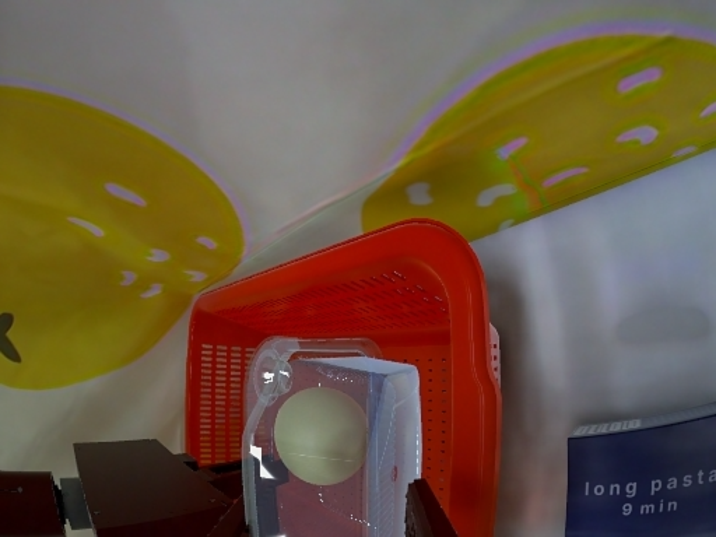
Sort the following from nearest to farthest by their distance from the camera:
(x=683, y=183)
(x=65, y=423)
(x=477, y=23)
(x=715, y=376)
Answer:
(x=477, y=23) < (x=715, y=376) < (x=683, y=183) < (x=65, y=423)

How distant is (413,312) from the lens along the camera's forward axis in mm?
223

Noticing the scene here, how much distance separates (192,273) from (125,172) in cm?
15.8

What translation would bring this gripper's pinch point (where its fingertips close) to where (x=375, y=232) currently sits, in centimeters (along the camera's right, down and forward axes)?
(1.4, -9.6, 7.0)

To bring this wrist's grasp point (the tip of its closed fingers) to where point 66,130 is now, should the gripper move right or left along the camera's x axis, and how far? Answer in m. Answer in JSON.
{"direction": "left", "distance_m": 0.120}

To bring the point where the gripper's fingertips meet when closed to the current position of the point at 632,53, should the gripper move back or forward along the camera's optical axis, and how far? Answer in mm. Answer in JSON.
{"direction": "back", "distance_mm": 19}

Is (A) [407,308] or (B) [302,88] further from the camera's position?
(A) [407,308]

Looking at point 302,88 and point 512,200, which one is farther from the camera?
point 512,200

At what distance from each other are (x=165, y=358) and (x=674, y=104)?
468mm

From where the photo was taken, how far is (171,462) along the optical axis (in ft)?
0.68

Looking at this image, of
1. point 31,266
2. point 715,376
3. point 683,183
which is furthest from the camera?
point 31,266

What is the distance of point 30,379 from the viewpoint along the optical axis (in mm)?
212

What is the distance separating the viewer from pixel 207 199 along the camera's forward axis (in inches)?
6.97

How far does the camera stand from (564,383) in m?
0.17

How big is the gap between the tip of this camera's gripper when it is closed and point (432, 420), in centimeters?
15.3

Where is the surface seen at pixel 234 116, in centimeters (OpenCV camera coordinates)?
(-4.9, -6.0, 12.2)

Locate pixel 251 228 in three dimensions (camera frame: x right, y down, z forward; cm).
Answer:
(-6.9, -2.6, 21.6)

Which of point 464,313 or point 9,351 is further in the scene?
point 9,351

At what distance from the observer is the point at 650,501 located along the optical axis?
0.314 ft

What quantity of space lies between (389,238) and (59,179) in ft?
0.56

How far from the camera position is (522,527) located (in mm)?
165

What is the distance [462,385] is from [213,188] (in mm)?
151

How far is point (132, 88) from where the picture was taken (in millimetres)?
97

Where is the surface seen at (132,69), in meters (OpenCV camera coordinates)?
(-0.079, -0.069, 0.089)

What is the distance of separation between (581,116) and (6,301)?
0.43 m

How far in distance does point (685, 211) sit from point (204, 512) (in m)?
0.32

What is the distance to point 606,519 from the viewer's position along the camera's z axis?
109mm
